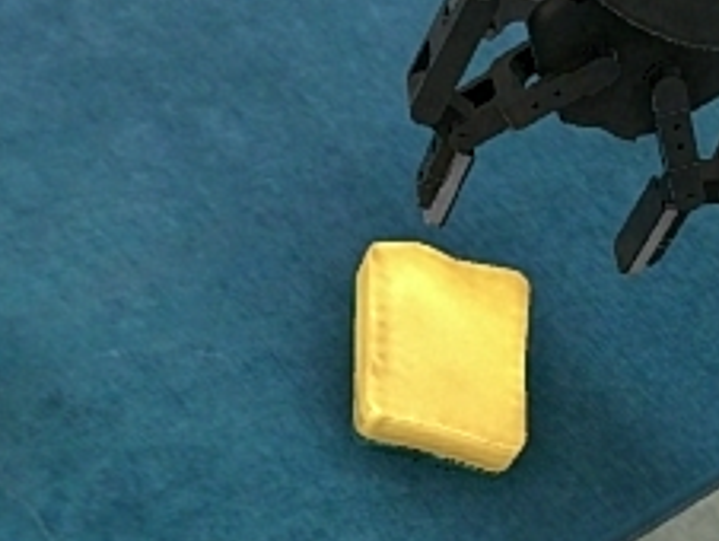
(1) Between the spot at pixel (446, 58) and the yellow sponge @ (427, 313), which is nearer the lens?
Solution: the spot at pixel (446, 58)
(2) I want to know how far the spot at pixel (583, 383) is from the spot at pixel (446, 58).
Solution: 0.188 m
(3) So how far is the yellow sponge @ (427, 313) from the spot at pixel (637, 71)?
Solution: 0.137 m
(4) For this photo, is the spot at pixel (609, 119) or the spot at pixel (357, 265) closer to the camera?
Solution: the spot at pixel (609, 119)
